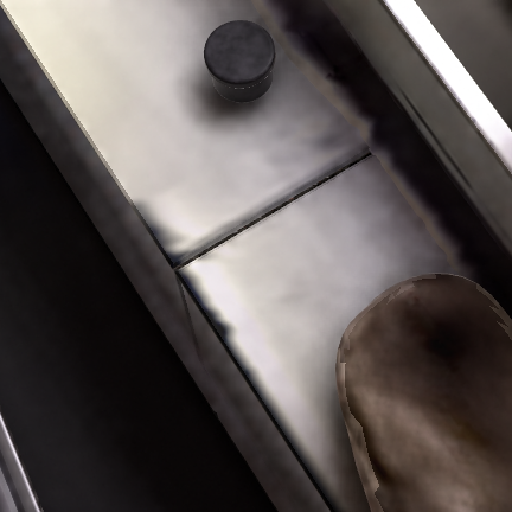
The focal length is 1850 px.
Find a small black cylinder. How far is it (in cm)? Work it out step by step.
Location: (245, 75)
Opposite edges: (240, 20), (240, 103)
Size in the image = 103 - 20 = 83 px
Real size ~ 1.5 cm
Depth = focal length * real size / size in the image = 1850 * 1.5 / 83 = 33.4 cm
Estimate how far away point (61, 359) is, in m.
0.43
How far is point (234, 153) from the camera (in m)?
0.34
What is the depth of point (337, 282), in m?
0.34
